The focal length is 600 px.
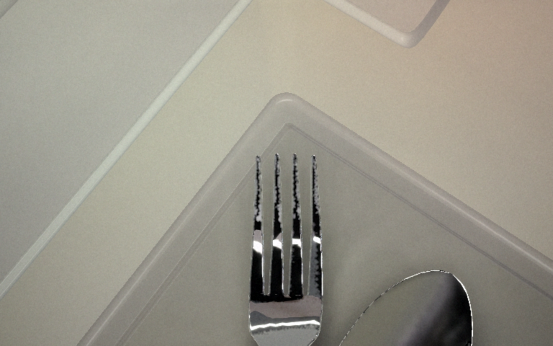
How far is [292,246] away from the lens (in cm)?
20.2

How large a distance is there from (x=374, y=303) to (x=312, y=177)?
0.044 meters

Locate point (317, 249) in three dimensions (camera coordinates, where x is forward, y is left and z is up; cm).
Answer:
(20.1, -1.4, -2.5)

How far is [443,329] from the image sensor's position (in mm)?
188

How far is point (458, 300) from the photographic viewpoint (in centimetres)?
18.4

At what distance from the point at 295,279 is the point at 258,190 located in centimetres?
3.3

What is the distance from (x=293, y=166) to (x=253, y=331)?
56mm

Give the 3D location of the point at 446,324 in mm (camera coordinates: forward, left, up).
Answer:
(187, -53, -47)

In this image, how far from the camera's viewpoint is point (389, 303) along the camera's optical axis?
18.9 centimetres

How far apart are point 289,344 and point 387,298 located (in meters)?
0.035

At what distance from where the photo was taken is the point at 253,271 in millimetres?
203

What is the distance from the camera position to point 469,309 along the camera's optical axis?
7.18 inches

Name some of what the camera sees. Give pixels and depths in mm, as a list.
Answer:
- silver fork (288,318): 200 mm

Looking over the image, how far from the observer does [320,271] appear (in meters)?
0.201

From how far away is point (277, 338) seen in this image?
0.196 meters
